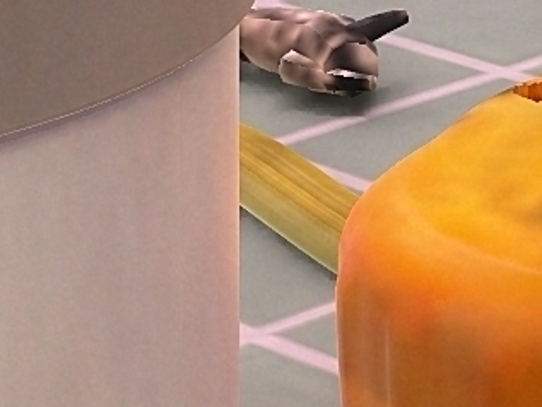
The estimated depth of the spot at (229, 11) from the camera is 0.316 m.
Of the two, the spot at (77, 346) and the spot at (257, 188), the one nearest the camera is the spot at (77, 346).
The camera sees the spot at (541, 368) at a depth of 0.354 m.
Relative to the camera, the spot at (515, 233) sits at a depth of 0.368 m.
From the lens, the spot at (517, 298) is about 0.357 m away.
